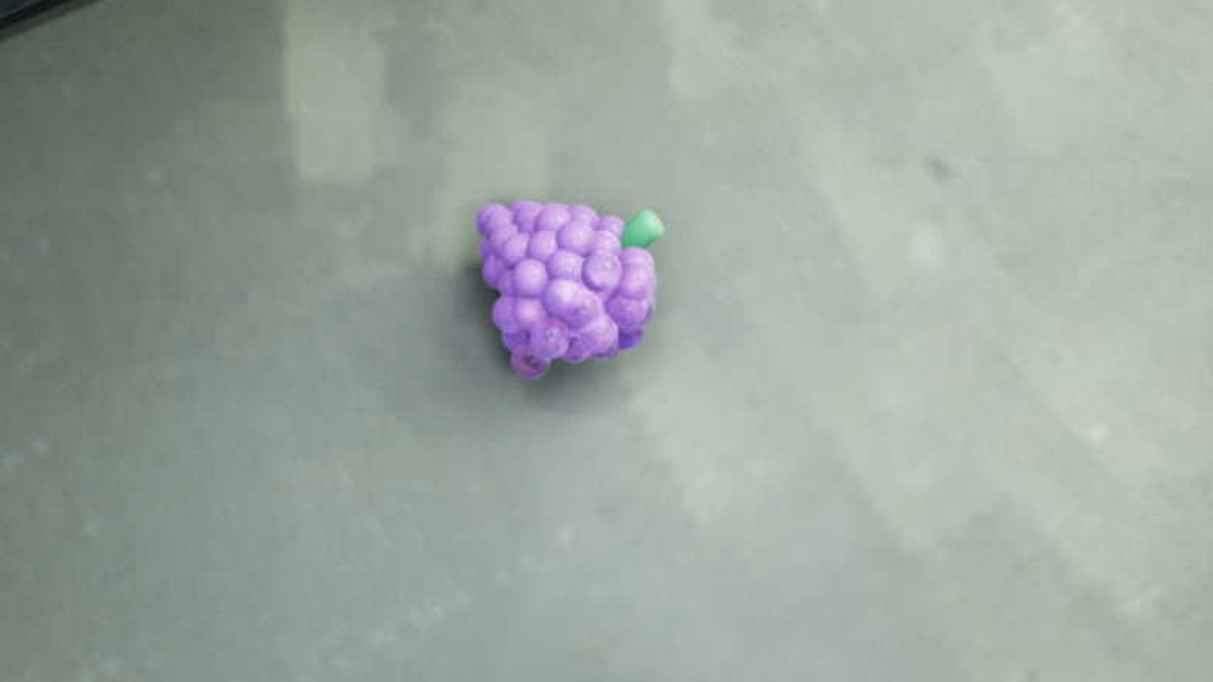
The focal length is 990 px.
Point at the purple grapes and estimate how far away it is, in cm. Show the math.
Position in the image: (538, 253)
Edge pixels: (498, 289), (655, 289)
Size in the image = 655 − 498 = 157 px
True size ≈ 4.7 cm
Distance = focal length × true size ÷ size in the image = 990 × 4.7 ÷ 157 = 29.6 cm
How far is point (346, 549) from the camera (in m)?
0.299
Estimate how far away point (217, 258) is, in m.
0.335
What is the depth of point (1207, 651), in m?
0.283
